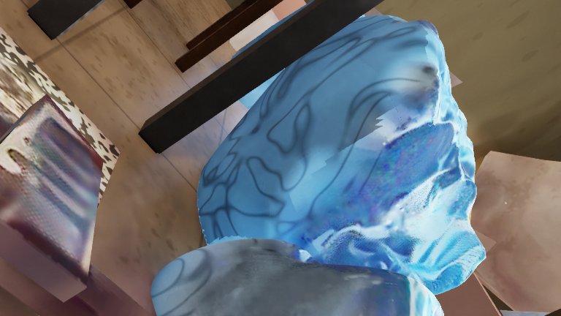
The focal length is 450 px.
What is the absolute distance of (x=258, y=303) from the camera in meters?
0.590

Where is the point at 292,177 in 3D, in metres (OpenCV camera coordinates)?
(0.019, 0.030, 0.707)

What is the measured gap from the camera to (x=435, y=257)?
0.708 m

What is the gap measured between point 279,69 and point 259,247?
318mm

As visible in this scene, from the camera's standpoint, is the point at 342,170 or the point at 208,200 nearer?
the point at 342,170

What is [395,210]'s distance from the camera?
2.313 feet

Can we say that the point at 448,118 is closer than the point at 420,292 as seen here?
No

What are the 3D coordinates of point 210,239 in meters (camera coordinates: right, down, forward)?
(-0.129, 0.149, 0.822)

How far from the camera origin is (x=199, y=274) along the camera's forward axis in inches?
24.27

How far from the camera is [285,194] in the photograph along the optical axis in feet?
2.322

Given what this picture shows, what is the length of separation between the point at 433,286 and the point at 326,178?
0.236 m

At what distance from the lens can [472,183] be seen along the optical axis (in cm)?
73.7

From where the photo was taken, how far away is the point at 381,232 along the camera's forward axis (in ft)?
2.328

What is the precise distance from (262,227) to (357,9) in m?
0.392

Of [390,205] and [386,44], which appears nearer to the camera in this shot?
[390,205]

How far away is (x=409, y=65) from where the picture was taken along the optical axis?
26.64 inches

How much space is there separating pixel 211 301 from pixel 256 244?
99mm

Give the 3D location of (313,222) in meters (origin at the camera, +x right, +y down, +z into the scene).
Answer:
(0.050, 0.097, 0.677)

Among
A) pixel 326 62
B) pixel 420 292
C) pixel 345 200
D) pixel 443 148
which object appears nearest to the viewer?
pixel 420 292

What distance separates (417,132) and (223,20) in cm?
90.2

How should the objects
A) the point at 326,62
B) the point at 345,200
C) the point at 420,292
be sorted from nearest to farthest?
the point at 420,292
the point at 345,200
the point at 326,62

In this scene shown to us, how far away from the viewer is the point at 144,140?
84.0cm

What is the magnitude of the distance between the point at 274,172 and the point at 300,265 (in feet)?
0.573
